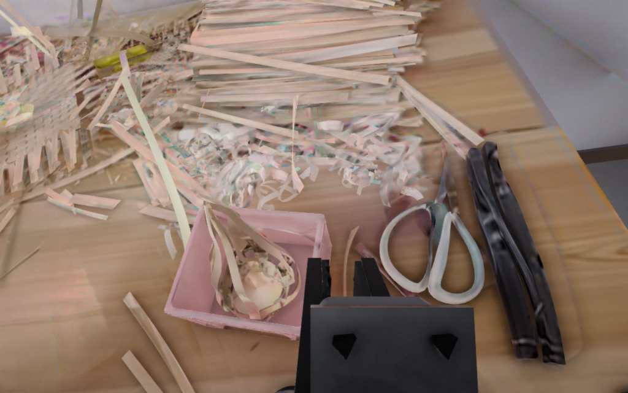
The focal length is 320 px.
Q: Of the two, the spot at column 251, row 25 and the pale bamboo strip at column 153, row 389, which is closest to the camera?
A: The pale bamboo strip at column 153, row 389 is in front.
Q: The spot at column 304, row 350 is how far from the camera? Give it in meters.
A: The camera is 0.098 meters from the spot at column 304, row 350.
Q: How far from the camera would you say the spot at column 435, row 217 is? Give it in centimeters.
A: It's 29.3 centimeters away.
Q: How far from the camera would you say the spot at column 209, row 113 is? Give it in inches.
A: It's 16.1 inches away.
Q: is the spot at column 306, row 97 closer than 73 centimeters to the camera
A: yes
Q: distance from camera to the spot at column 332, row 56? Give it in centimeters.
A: About 42.4 centimeters.
